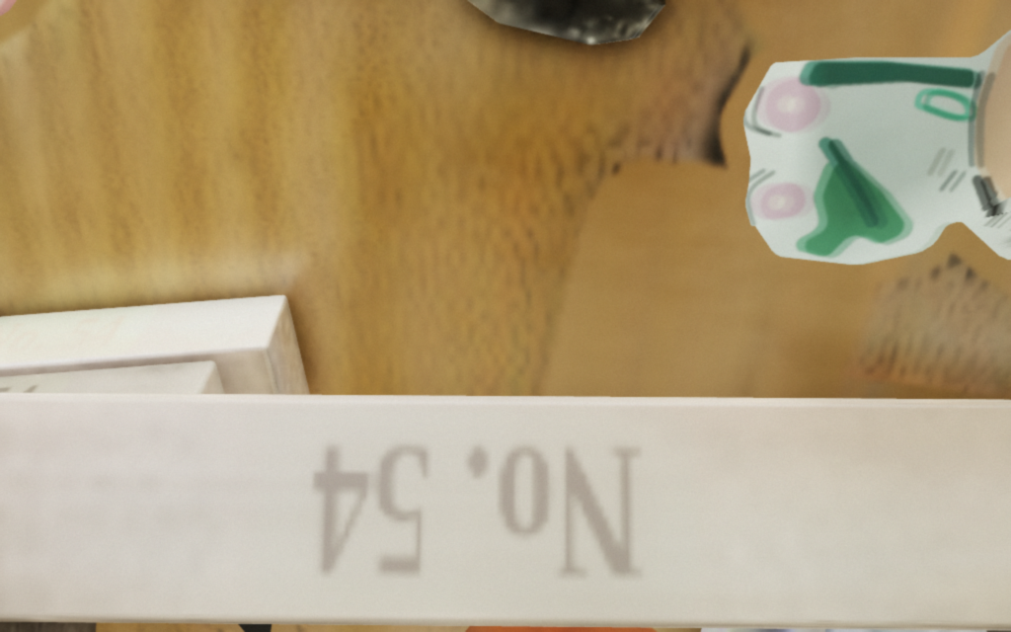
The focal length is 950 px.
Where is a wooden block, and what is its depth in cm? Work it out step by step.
Pixel: (173, 467)
Opposite edges: (504, 625), (506, 396)
Span in the image = √((506 − 504)² + (625 − 396)²) = 229 px
Real span ≈ 1.4 cm
Distance = focal length × real span ÷ span in the image = 950 × 1.4 ÷ 229 = 5.8 cm
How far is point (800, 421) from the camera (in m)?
0.061
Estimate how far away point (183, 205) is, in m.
0.132
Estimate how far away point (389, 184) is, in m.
0.130
